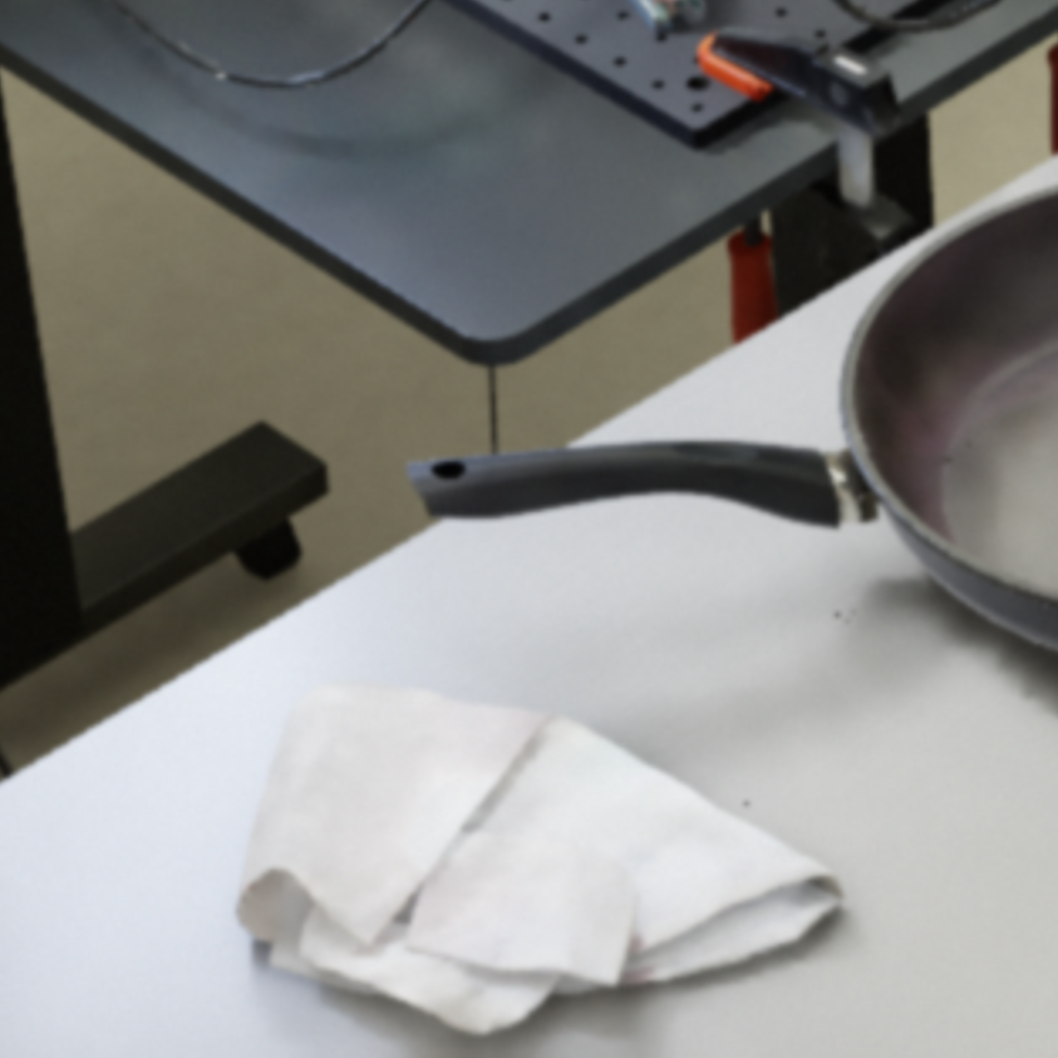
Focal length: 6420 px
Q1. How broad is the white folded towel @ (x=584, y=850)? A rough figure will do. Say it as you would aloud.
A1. twenty-one centimetres

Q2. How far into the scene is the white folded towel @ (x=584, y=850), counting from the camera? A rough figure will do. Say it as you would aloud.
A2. two hundred fifty-one centimetres

